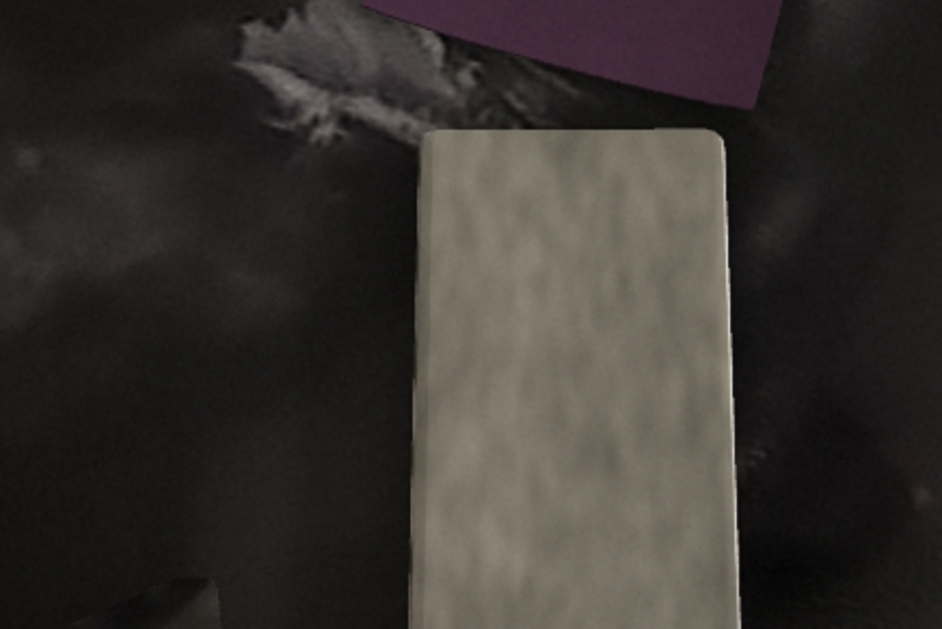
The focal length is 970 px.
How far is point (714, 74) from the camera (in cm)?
17.7
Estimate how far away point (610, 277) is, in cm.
15.9
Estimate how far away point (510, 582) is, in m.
0.152
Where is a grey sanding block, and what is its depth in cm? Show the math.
Position in the image: (569, 437)
Edge pixels: (412, 431), (734, 431)
Size in the image = 734 - 412 = 322 px
True size: about 5.1 cm
Distance = focal length * true size / size in the image = 970 * 5.1 / 322 = 15.4 cm
